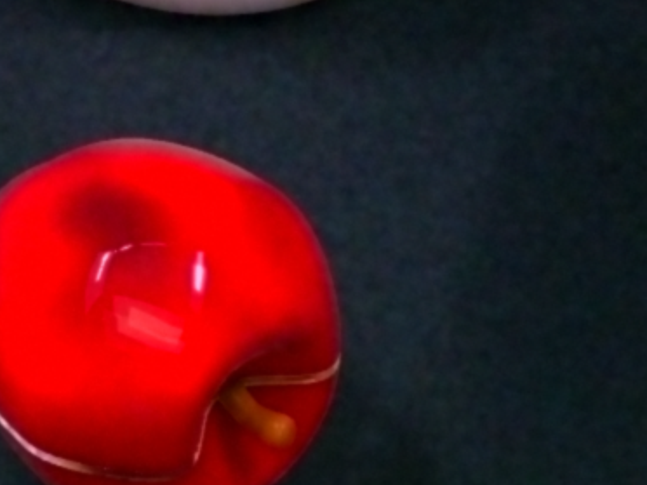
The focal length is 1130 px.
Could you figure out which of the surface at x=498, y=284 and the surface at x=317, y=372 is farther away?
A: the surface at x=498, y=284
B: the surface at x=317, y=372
A
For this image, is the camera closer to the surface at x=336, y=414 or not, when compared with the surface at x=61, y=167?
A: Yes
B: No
B
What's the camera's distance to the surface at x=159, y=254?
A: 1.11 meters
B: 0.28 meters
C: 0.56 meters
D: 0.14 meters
D
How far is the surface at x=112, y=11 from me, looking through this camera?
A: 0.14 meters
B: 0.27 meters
B
